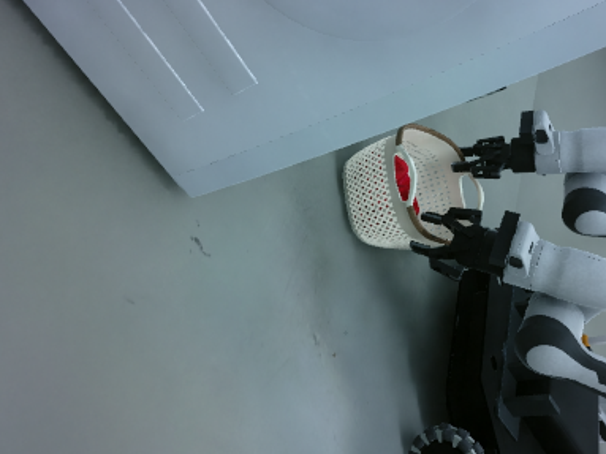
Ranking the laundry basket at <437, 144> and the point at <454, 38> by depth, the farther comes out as the laundry basket at <437, 144>.
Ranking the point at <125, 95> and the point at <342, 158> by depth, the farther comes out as the point at <342, 158>.
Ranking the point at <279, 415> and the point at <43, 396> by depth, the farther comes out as the point at <279, 415>.
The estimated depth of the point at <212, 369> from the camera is 85.1 centimeters.
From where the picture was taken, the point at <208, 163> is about 79.8 centimeters away.
